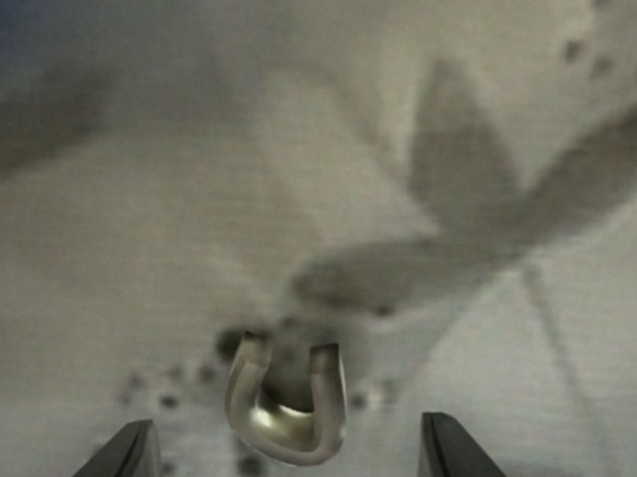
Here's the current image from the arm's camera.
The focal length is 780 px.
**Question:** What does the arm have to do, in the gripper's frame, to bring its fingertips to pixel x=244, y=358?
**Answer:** Left: 0.005 m, up: 0.007 m, forward: 0.011 m

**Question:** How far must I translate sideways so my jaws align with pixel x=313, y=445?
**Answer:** Right: 0.004 m

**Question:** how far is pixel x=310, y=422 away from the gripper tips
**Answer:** 0.016 m

